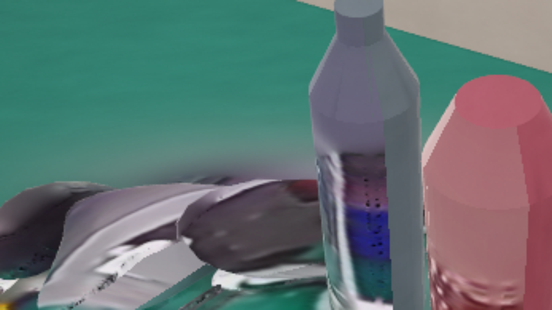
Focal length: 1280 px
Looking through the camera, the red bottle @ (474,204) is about 58.6 cm away.
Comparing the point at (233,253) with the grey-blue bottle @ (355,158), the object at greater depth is the point at (233,253).
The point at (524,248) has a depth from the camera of 60.2 cm.
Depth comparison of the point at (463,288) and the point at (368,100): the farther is the point at (368,100).
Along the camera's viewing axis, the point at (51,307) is 87.2 cm out.
